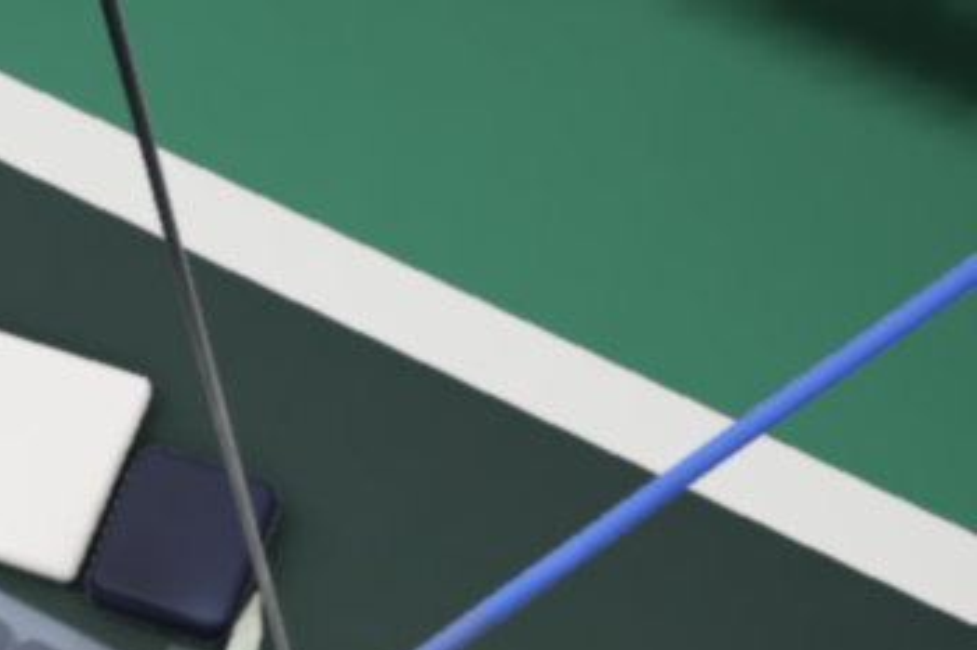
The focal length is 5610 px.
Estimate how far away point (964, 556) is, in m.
2.157
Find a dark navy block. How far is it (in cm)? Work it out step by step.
Pixel: (180, 553)
Edges: (153, 627), (208, 460)
Span in the image = √((208 - 153)² + (627 - 460)²) = 176 px
Actual span ≈ 7.0 cm
Distance from the camera = focal length · actual span / span in the image = 5610 · 7.0 / 176 = 223.1 cm
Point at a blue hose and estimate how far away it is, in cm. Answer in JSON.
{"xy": [467, 631], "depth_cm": 189.3}
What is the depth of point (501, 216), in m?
2.233
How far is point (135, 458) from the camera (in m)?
2.170
